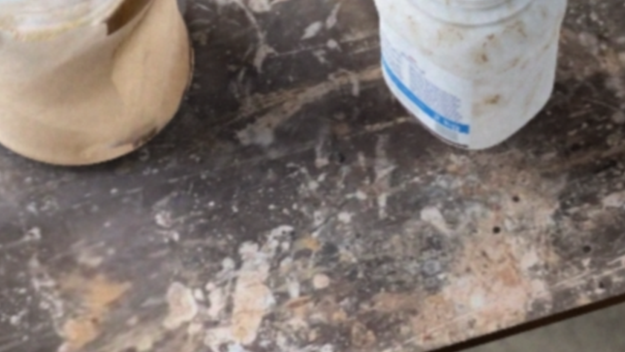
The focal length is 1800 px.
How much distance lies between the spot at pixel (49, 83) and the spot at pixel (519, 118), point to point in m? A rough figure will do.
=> 0.3 metres
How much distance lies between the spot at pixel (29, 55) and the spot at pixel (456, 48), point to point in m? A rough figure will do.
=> 0.3 metres
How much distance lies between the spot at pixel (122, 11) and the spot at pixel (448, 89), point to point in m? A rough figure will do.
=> 0.2 metres
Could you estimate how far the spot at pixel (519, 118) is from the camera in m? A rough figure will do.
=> 1.3 metres
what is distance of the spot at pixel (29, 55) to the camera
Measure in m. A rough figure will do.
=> 1.3 metres
